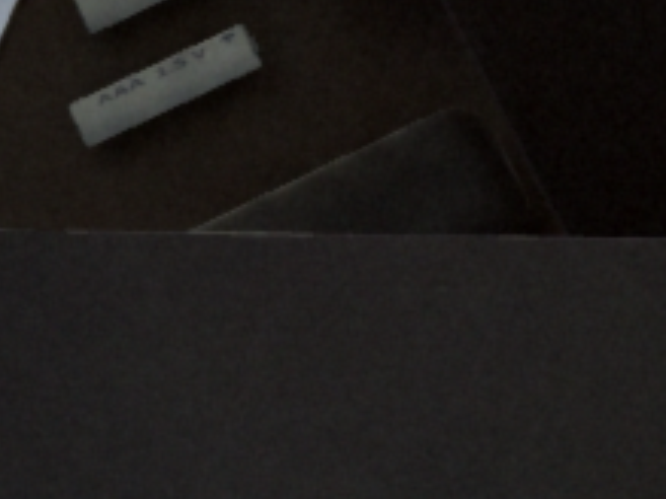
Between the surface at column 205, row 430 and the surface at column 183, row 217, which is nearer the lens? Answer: The surface at column 205, row 430.
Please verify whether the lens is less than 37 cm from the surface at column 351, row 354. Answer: No.
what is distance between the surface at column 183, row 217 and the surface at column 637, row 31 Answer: 32.3 cm.
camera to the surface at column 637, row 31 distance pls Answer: 60.0 cm.
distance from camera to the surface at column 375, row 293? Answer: 54.2 cm.
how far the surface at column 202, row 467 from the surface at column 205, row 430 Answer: 0.6 cm.
